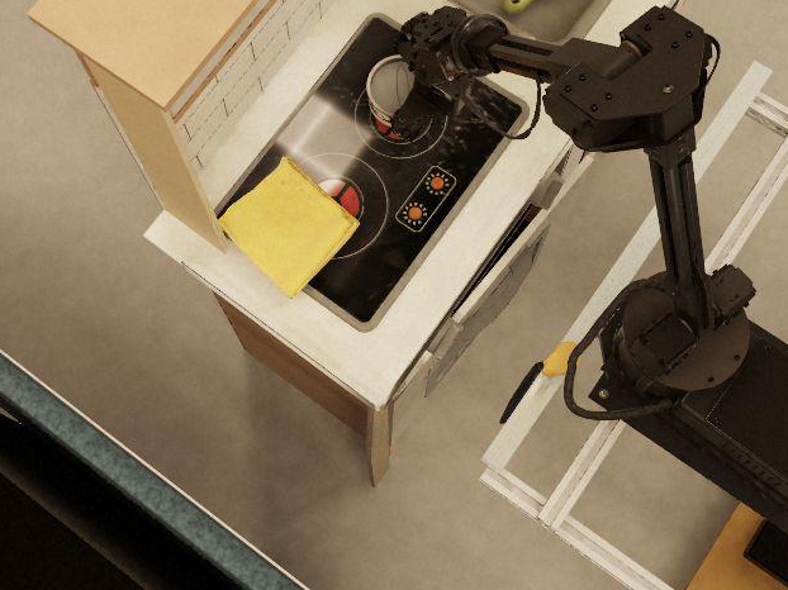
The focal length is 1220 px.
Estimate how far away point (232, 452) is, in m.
1.78
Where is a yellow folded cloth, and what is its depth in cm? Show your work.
Pixel: (284, 213)
Edge pixels: (250, 191), (326, 262)
Span in pixels = sqrt((326 - 250)^2 + (262 - 191)^2) = 104 px
Real span: about 10.1 cm
Depth = focal length * real span / span in pixels = 1220 * 10.1 / 104 = 118.5 cm
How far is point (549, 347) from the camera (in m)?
1.80
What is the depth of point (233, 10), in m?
0.77
